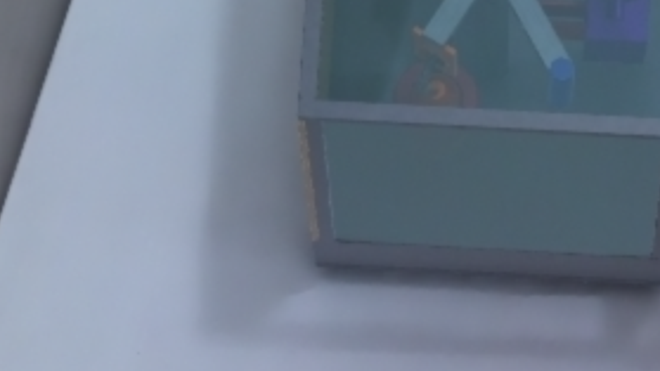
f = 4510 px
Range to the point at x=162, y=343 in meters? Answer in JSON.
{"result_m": 2.30}

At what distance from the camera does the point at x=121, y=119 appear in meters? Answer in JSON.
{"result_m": 2.34}

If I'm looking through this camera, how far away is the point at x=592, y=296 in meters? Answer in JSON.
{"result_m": 2.30}

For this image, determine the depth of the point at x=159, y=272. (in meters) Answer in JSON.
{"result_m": 2.31}

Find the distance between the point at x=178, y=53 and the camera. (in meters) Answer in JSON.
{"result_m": 2.35}

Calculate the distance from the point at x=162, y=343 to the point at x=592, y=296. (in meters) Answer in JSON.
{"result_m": 0.22}

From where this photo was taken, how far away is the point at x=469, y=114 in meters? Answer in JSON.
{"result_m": 2.06}

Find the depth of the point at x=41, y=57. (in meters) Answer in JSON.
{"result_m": 2.36}

